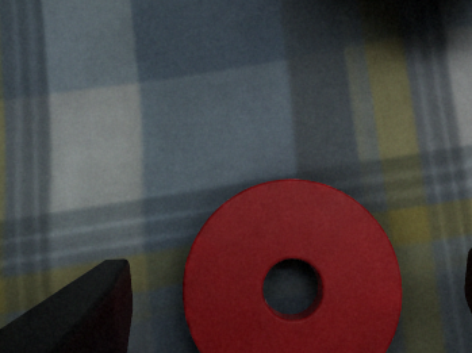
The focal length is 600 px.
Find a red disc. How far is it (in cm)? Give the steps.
Pixel: (230, 334)
Edge pixels: (182, 291), (401, 291)
Size in the image = 401 − 182 = 219 px
True size ≈ 4.3 cm
Depth = focal length × true size / size in the image = 600 × 4.3 / 219 = 11.8 cm
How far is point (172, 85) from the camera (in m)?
0.132
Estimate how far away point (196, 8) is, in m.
0.134
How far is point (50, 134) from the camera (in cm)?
13.0
